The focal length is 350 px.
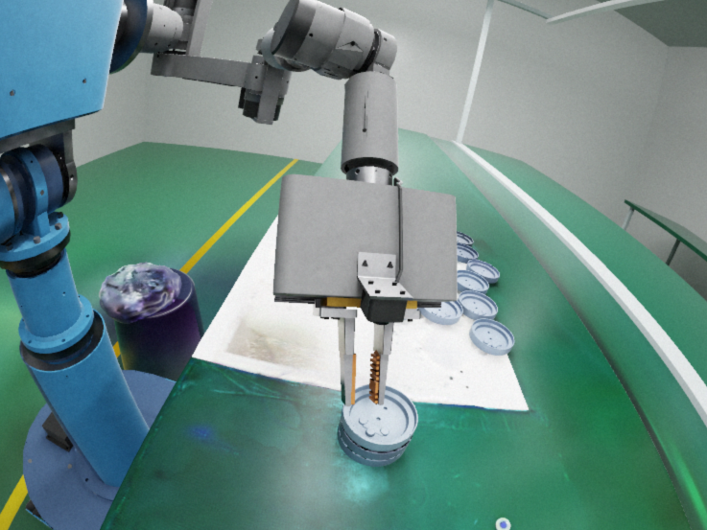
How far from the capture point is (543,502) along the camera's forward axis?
0.766 feet

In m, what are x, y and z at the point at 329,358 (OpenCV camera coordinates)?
(-0.026, 0.102, 0.366)

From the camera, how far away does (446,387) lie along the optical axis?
35.4 cm

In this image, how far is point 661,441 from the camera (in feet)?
0.989

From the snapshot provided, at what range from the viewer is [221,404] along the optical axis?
0.286 metres

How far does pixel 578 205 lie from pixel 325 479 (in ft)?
5.834

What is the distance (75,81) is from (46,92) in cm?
4.5

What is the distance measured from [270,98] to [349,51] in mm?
296

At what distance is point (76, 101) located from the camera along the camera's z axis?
0.272 metres

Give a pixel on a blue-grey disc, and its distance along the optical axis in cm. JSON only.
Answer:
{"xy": [499, 335], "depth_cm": 44.4}

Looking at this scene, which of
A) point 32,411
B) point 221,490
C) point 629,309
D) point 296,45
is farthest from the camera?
point 32,411

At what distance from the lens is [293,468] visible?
24.7 cm

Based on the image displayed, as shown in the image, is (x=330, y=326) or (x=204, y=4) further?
(x=204, y=4)

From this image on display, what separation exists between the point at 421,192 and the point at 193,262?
5.925 ft

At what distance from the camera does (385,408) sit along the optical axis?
0.940ft

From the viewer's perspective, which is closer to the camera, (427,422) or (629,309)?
(427,422)

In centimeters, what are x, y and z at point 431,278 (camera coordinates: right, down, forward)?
(5.6, 1.0, 24.7)

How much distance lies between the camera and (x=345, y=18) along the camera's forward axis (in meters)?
0.235
